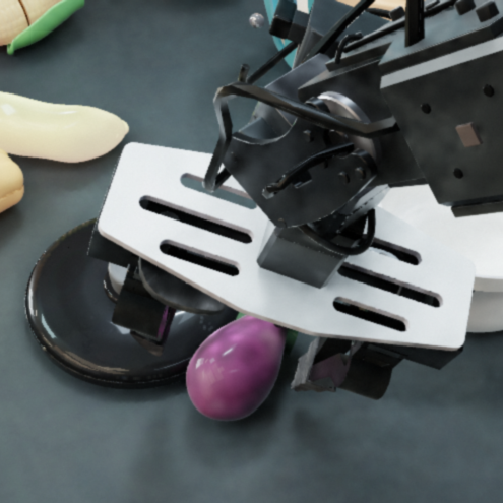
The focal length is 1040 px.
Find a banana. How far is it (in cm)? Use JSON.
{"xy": [69, 125], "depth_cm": 57.6}
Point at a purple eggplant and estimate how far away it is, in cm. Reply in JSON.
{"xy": [240, 381], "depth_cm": 48.0}
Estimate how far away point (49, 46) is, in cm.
66.3
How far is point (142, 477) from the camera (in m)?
0.486
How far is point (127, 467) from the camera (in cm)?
48.8
